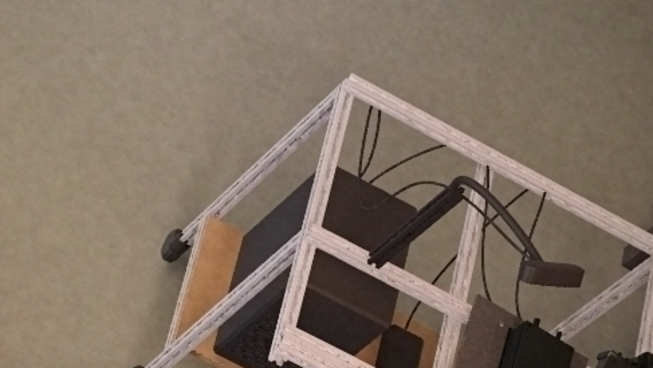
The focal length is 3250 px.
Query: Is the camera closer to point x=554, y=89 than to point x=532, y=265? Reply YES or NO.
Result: NO
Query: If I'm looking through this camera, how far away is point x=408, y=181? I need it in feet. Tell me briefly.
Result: The distance from the camera to point x=408, y=181 is 17.6 feet.
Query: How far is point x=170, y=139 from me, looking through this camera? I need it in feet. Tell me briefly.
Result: From the viewpoint of this photo, point x=170, y=139 is 16.9 feet away.
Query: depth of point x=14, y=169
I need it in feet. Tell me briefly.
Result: Point x=14, y=169 appears at a camera distance of 16.3 feet.
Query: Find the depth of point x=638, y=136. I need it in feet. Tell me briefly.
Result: Along the camera's viewing axis, point x=638, y=136 is 18.7 feet out.
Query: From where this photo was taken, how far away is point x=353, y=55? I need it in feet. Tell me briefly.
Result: The z-distance from the camera to point x=353, y=55 is 17.8 feet.
